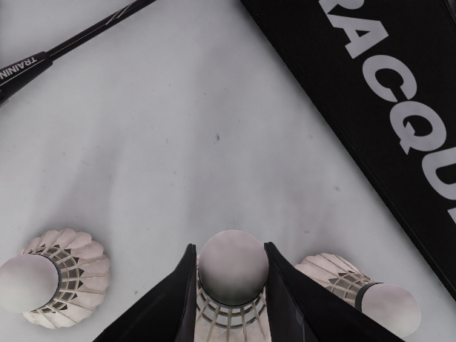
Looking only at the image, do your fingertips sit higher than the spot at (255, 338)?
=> Yes
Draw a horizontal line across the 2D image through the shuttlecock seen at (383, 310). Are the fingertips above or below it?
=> Above
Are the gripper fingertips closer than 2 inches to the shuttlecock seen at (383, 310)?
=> No
